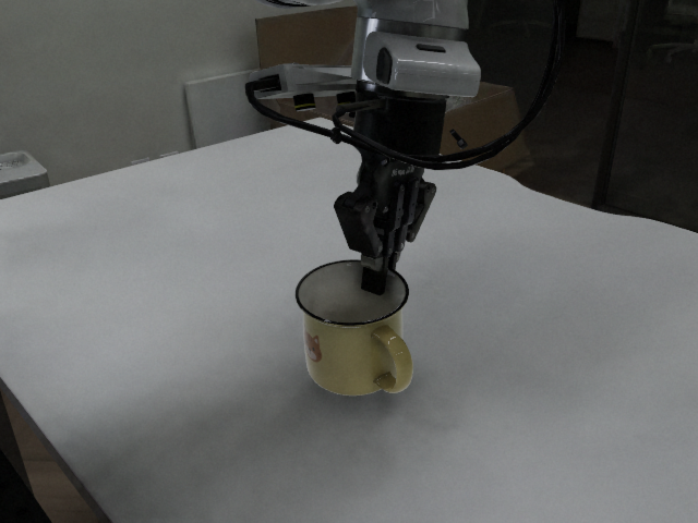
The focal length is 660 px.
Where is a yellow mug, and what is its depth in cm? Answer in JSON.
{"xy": [353, 327], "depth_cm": 52.4}
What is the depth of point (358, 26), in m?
0.509
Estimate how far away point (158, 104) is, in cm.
229.3
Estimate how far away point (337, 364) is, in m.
0.548
